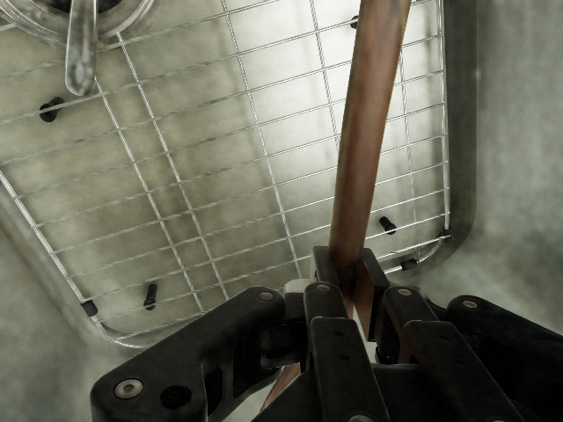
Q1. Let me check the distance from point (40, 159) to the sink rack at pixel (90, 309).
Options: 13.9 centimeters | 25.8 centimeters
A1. 13.9 centimeters

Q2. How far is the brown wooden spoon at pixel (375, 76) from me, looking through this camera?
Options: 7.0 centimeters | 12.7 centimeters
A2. 12.7 centimeters

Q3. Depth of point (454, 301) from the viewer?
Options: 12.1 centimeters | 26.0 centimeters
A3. 12.1 centimeters

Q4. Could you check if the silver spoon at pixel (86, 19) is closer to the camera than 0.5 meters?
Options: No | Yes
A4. Yes

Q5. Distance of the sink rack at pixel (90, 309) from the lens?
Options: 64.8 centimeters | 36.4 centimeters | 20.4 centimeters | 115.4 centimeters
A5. 36.4 centimeters

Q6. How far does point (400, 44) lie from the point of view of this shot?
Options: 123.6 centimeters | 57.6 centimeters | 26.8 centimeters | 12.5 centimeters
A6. 12.5 centimeters

